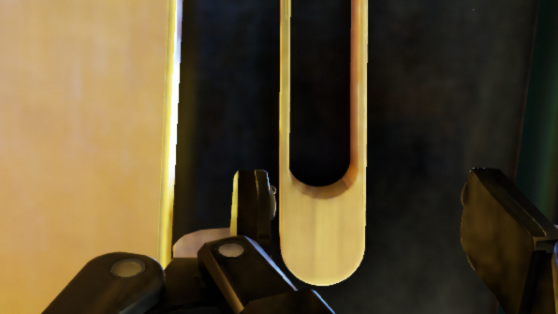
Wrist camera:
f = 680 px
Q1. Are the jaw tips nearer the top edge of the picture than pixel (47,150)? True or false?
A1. False

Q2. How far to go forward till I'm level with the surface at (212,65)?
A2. Roughly 5.2 centimeters

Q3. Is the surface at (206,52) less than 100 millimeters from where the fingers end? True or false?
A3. True

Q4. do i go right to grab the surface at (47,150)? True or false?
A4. False

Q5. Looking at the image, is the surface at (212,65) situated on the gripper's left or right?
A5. Left

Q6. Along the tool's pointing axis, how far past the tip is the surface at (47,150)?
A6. Roughly 2.9 centimeters

